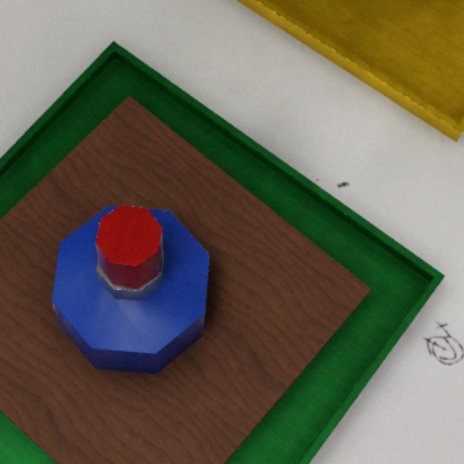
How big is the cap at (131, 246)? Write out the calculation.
Physical size ≈ 2.5 cm
Endpoints: (96, 241), (162, 252)
Size in pixels = √((162 − 96)² + (252 − 241)²) = 67 px
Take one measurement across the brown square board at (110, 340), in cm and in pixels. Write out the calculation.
Physical size ≈ 14.9 cm
Endpoints: (25, 434), (248, 192)
Size in pixels = √((248 − 25)² + (434 − 192)²) = 329 px
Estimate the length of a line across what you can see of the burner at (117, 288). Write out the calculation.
Physical size ≈ 6.4 cm
Endpoints: (54, 283), (206, 296)
Size in pixels = √((206 − 54)² + (296 − 283)²) = 153 px
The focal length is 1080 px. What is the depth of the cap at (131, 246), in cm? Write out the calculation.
Distance from the camera = focal length × physical size / size in pixels = 1080 × 2.5 / 67 = 40.3 cm
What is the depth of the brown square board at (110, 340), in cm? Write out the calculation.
Distance from the camera = focal length × physical size / size in pixels = 1080 × 14.9 / 329 = 48.9 cm
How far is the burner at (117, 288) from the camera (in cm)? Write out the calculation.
Distance from the camera = focal length × physical size / size in pixels = 1080 × 6.4 / 153 = 45.2 cm
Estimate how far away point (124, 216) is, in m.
0.413
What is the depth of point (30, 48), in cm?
54.7
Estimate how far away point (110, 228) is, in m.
0.411
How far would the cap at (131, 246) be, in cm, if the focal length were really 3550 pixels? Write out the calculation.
Distance from the camera = focal length × physical size / size in pixels = 3550 × 2.5 / 67 = 132.5 cm
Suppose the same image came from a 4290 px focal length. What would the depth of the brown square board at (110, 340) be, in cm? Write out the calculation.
Distance from the camera = focal length × physical size / size in pixels = 4290 × 14.9 / 329 = 194.3 cm
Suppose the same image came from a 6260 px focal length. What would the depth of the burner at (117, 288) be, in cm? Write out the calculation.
Distance from the camera = focal length × physical size / size in pixels = 6260 × 6.4 / 153 = 261.9 cm
